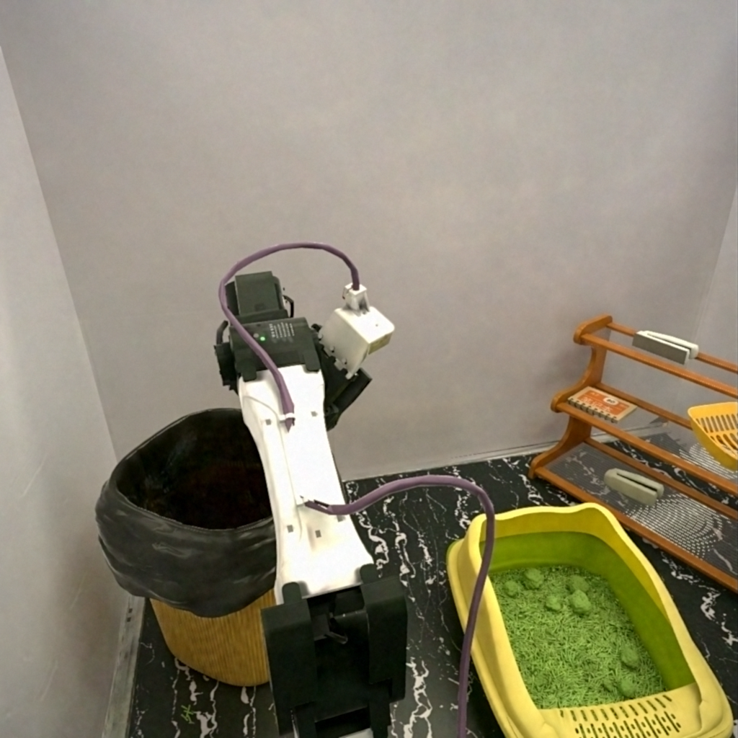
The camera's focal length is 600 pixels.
How far does the stapler at 654,491 sit from the brown wooden shelf rack at 667,439?
distance from the brown wooden shelf rack at 667,439 to the stapler at 654,491 is roughly 10.7 cm
How far does the litter scoop at 726,458 sit from the orange booklet at 612,410?
distance from the orange booklet at 612,410 to the litter scoop at 726,458 is roughly 38.5 cm
How far does the point at 648,406 sit from the point at 291,354?
distance from the point at 291,354 to the point at 648,406 is roughly 90.0 cm
How far does the point at 427,218 sit from the point at 469,515?
distance from the point at 469,515 to the point at 427,218 is roughly 54.3 cm
How far does the point at 324,488 sit from the point at 583,408?
distance from the point at 583,408 to the point at 324,488 is roughly 85.0 cm
Which is the far one, the orange booklet at 612,410 or the litter scoop at 726,458?
Seen from the camera, of the orange booklet at 612,410 and the litter scoop at 726,458 the further one is the orange booklet.
